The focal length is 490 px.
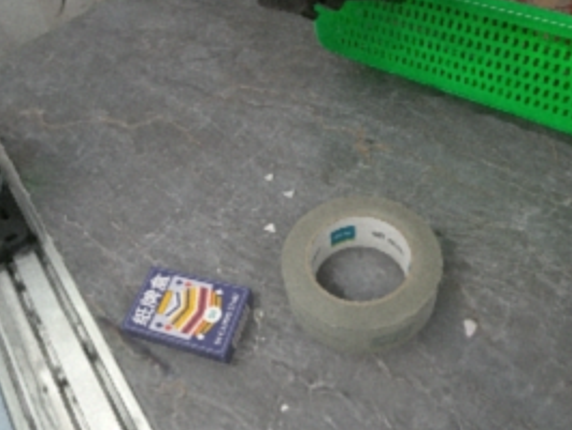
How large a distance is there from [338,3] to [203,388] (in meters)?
0.289

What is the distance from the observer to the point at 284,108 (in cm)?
53.1

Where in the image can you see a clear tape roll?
(306, 248)

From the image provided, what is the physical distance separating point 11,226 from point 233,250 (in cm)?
22.0

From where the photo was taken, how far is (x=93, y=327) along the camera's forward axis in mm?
398

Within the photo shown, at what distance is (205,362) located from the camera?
37.0cm

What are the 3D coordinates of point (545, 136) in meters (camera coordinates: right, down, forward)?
(0.229, -0.069, 0.459)

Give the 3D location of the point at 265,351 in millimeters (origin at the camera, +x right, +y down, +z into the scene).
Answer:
(-19, 106, 369)

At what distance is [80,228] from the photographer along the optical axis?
468mm

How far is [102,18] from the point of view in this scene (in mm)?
704

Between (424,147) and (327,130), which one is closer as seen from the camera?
(424,147)

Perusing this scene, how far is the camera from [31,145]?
55.6 centimetres

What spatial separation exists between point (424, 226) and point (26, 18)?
26.69 inches

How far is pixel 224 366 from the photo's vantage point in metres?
0.366

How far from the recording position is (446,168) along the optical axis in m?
0.451

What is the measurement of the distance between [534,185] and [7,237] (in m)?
0.476
